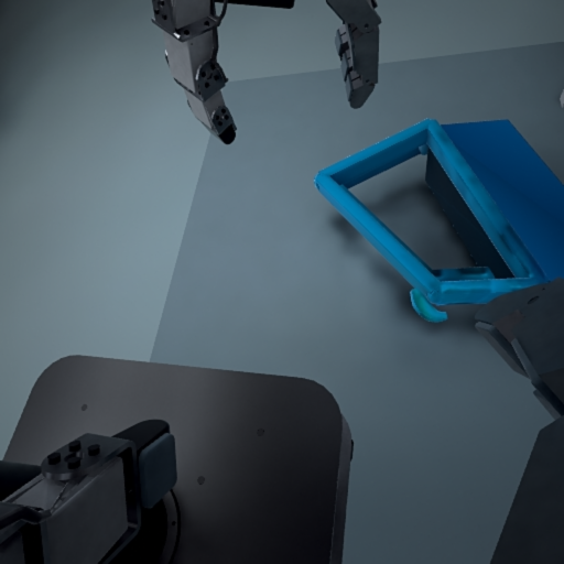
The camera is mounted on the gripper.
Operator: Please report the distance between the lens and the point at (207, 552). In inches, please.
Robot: 26 inches
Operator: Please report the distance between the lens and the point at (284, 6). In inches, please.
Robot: 13 inches
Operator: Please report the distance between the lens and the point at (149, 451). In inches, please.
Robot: 6 inches
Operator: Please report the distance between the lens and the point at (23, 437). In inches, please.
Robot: 33 inches
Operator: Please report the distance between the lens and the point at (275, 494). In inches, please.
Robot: 27 inches
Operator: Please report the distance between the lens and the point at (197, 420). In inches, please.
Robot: 30 inches
